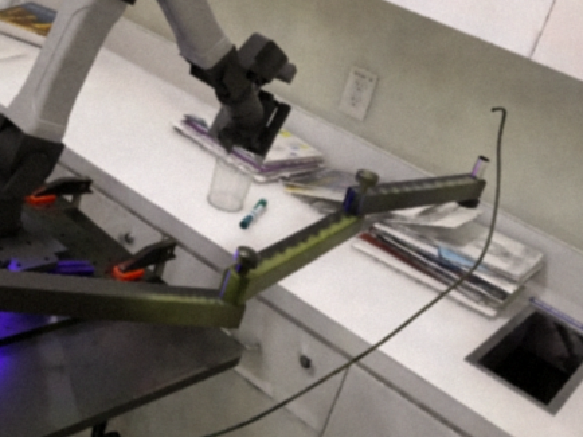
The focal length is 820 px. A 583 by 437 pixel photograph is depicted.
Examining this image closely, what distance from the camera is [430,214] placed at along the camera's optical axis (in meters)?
1.717

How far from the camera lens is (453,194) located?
101.5 cm

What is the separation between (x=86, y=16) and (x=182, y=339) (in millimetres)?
415

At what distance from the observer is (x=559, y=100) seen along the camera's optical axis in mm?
1711

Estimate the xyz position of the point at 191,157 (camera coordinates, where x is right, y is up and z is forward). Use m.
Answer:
(-0.225, 0.136, 1.837)

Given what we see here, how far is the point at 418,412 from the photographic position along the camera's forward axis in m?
1.336

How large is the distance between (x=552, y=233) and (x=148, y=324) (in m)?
1.033

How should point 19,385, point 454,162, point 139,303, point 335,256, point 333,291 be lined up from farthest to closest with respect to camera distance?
point 454,162 > point 335,256 > point 333,291 > point 19,385 > point 139,303

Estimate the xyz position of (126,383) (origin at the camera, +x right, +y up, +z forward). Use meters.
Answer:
(-0.188, -0.188, 0.944)

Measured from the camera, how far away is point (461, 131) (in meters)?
1.845

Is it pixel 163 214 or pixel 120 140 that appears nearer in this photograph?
pixel 163 214

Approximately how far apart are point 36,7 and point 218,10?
60.4 centimetres

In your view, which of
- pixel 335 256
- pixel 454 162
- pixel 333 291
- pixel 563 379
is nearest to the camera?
pixel 333 291

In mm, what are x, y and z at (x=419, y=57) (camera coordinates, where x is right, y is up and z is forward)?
(292, 368, 1865)

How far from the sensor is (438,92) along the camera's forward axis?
1.857m

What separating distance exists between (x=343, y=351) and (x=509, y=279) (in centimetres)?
40.7

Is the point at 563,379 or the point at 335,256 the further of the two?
the point at 563,379

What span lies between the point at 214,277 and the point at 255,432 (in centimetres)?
29.5

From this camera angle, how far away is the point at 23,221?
1105 millimetres

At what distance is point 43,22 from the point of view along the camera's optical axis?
2.283m

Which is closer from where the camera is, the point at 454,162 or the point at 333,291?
the point at 333,291

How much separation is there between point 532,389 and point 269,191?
698 millimetres

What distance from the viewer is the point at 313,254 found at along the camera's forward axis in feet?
2.693
